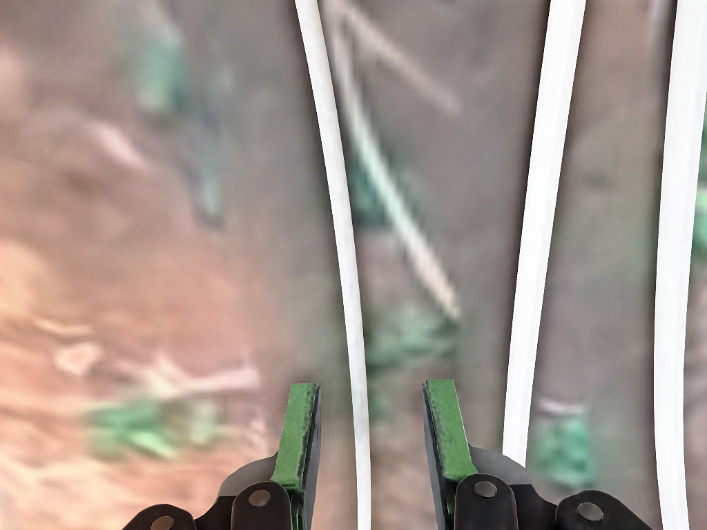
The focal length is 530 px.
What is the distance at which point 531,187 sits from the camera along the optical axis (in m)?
0.133

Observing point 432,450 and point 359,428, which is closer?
point 432,450

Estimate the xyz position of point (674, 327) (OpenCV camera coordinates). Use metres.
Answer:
(0.087, 0.017, 0.144)

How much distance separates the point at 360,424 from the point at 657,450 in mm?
98

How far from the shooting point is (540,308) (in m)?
0.139

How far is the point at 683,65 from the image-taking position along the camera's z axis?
121 millimetres

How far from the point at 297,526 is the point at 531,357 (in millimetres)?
76

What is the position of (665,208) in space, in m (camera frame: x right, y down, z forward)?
(0.080, -0.014, 0.137)

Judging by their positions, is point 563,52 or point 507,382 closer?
point 563,52

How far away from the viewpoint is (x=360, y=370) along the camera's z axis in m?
0.152

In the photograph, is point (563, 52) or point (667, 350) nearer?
point (563, 52)

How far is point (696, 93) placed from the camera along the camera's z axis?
0.119 meters

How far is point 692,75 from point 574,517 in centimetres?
9.8

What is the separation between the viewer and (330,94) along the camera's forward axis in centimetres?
12.5

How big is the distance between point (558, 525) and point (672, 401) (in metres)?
0.076

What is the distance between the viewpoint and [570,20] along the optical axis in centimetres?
11.3

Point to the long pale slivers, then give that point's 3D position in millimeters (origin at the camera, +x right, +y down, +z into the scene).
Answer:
(686, 73), at (75, -43, 120)

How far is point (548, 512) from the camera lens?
108 millimetres
